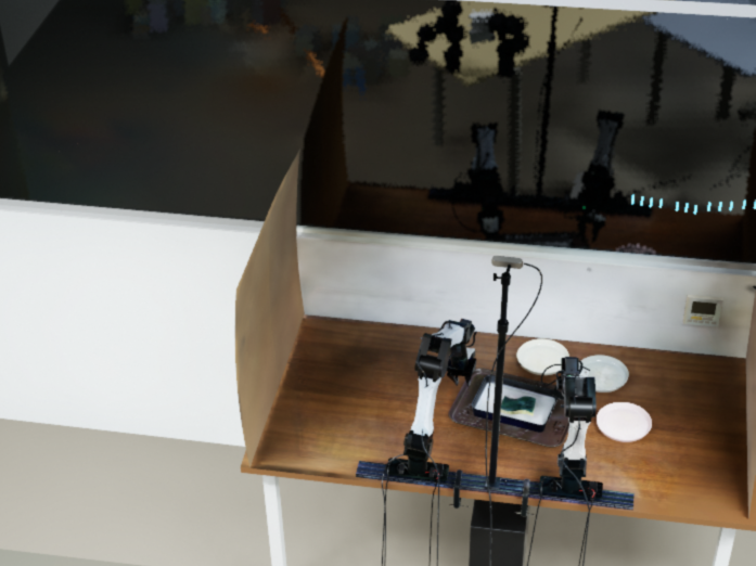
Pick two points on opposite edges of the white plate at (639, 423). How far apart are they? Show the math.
True size ≈ 18.3 cm
Edges: (596, 422), (651, 422)
Size in the image = 651 - 596 = 55 px
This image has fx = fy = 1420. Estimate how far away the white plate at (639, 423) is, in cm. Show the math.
Distance = focal length × true size / size in the image = 1420 × 18.3 / 55 = 472.5 cm
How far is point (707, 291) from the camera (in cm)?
487.9
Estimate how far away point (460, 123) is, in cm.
467.0
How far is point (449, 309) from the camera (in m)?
5.16
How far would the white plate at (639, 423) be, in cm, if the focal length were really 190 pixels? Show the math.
Distance = focal length × true size / size in the image = 190 × 18.3 / 55 = 63.2 cm
